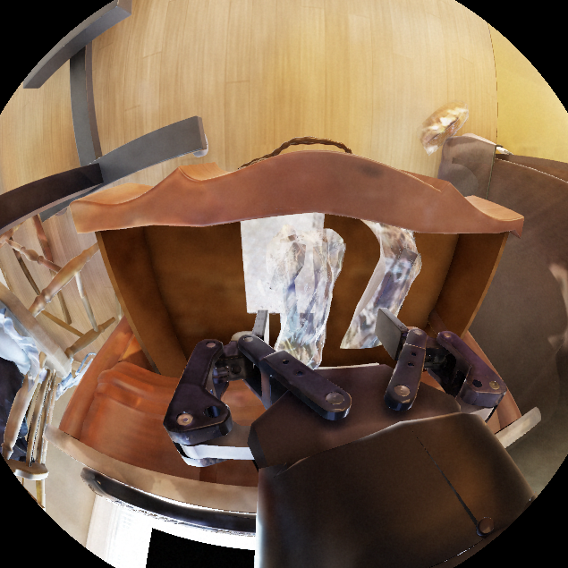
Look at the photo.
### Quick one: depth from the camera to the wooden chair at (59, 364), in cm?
About 33.5 centimeters

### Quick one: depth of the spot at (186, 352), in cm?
About 33.1 centimeters

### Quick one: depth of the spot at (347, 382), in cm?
About 8.4 centimeters

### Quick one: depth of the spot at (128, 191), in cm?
About 17.0 centimeters

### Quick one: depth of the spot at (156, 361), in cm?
About 24.5 centimeters

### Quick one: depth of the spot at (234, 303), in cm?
About 27.9 centimeters

